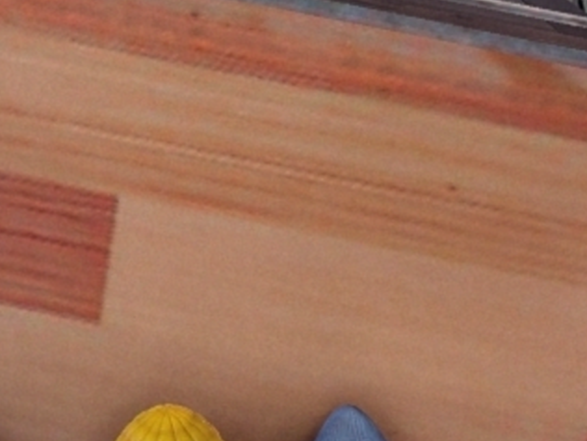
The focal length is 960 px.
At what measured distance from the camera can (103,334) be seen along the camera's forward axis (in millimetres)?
207

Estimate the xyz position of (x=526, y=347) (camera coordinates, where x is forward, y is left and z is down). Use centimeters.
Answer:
(20.2, -4.8, 2.6)

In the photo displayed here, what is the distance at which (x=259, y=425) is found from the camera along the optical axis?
8.38 inches

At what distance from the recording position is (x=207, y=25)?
0.181 metres

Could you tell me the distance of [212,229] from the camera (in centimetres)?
19.7

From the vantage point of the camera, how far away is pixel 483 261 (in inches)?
7.71

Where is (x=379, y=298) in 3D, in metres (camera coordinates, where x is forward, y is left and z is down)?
(0.200, -0.018, 0.016)

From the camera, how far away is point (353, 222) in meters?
0.194

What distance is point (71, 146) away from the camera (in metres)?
0.192

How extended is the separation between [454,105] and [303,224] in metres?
0.038

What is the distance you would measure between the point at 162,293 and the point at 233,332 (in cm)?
1.7

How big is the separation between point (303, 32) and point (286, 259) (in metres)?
0.047

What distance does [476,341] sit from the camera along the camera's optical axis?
202 mm

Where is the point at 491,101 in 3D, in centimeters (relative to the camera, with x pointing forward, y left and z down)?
(18.4, -3.8, -2.3)

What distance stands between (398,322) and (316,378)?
0.071ft

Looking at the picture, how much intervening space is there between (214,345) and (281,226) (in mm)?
31

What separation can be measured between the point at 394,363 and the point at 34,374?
3.09 inches

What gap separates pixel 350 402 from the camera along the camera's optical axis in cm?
21.0
